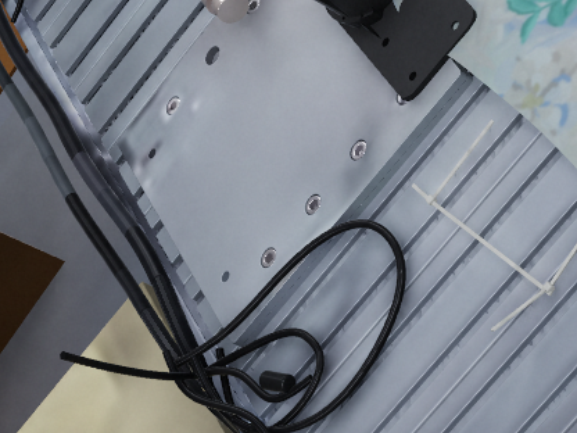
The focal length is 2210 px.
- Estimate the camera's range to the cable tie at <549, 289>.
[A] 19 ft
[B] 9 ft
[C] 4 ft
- C
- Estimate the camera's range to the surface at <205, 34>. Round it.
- 5 ft.
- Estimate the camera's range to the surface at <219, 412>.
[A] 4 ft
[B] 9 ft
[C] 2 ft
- A
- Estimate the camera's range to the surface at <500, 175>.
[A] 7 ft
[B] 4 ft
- B
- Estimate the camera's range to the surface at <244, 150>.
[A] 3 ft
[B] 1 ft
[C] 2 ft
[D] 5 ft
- D
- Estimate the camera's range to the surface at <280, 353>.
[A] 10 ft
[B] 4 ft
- B
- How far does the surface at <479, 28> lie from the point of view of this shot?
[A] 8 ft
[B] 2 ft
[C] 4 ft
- C
